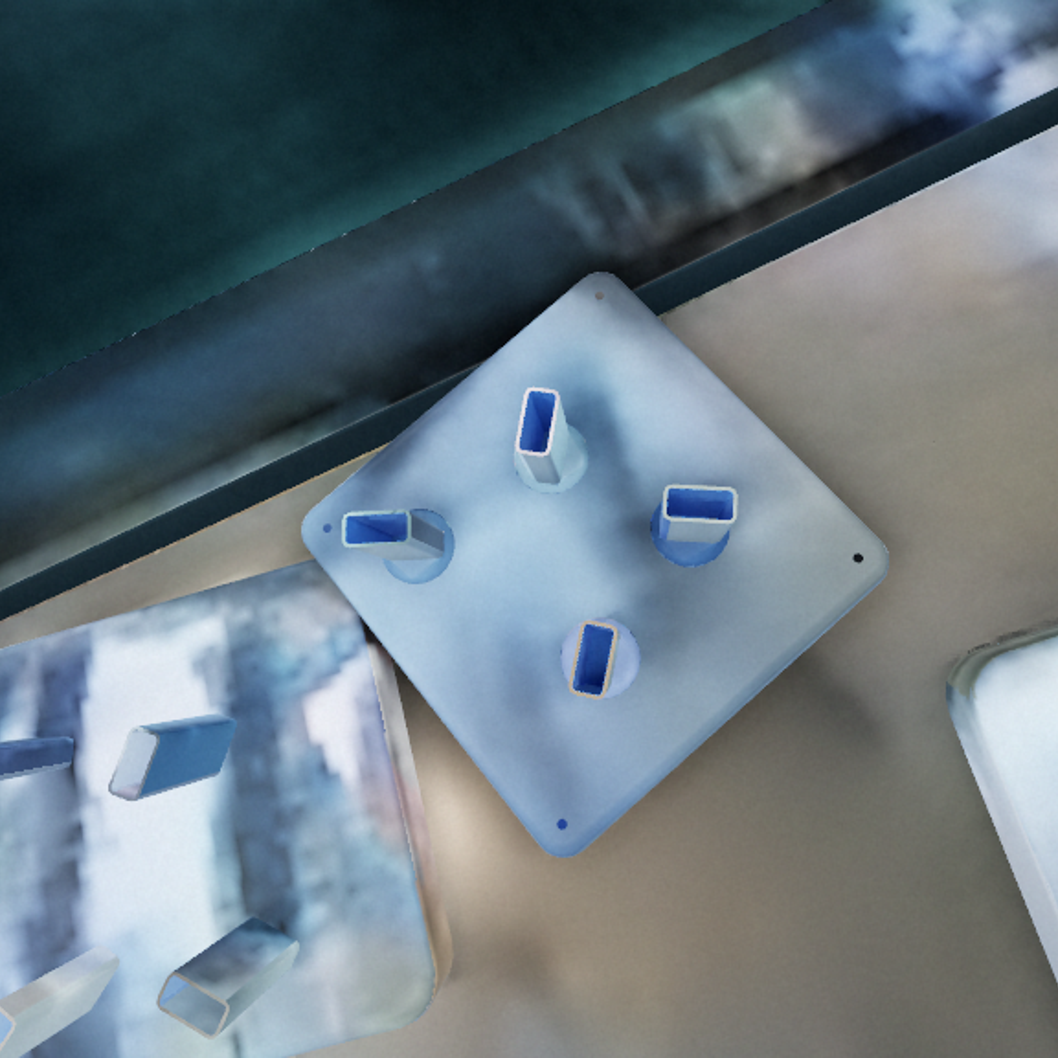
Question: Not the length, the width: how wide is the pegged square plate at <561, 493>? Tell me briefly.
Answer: The span of the pegged square plate at <561, 493> from edge to edge is 0.133 meters.

